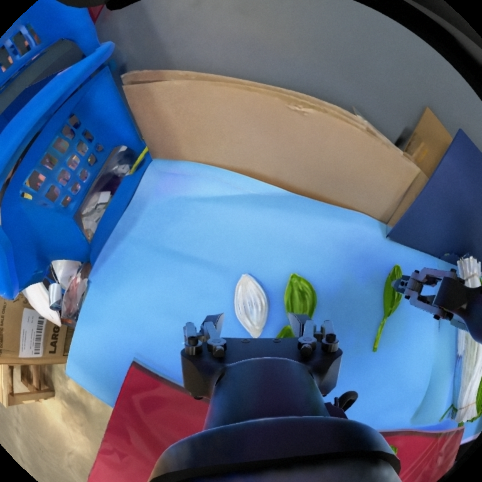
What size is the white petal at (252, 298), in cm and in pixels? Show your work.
Physical size ~ 6.9 cm
Edges: (249, 333), (254, 278)
Size in the image = sqrt((254 - 249)**2 + (333 - 278)**2) = 55 px
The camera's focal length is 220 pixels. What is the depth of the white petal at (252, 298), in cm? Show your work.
Distance from the camera = focal length * physical size / size in the image = 220 * 6.9 / 55 = 27.6 cm
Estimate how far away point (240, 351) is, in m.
0.11
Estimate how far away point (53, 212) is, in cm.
23.2
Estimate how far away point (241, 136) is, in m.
0.27
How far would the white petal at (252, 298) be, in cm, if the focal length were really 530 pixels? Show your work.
Distance from the camera = focal length * physical size / size in the image = 530 * 6.9 / 55 = 66.5 cm
